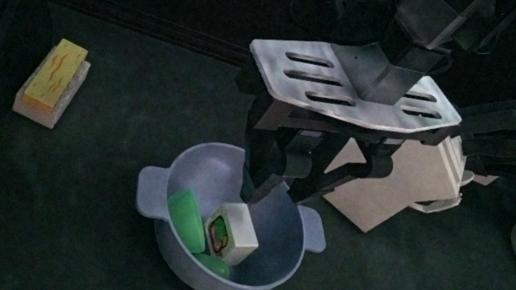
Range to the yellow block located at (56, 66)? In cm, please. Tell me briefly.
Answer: 40.9 cm.
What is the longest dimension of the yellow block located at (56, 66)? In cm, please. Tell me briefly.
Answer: About 7.7 cm, I think.
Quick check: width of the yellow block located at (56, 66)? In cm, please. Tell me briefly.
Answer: roughly 4.0 cm
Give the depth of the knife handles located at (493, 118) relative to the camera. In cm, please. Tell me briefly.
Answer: I'd say 41.1 cm.
